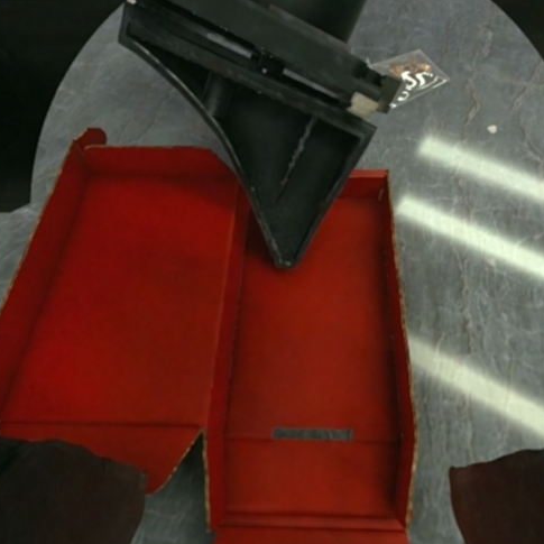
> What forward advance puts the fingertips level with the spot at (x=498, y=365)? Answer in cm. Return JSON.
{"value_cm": 6.2}
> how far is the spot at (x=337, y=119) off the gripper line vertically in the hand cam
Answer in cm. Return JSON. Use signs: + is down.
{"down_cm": -10.5}
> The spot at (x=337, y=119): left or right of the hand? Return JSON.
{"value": "right"}
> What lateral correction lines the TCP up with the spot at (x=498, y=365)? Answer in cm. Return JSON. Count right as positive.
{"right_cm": 9.2}
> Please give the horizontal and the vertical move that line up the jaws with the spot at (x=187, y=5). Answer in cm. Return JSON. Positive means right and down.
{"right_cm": -3.5, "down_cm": -13.4}
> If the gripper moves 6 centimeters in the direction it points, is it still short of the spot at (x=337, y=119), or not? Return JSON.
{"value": false}
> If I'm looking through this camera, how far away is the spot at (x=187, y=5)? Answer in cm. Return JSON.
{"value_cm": 10.3}
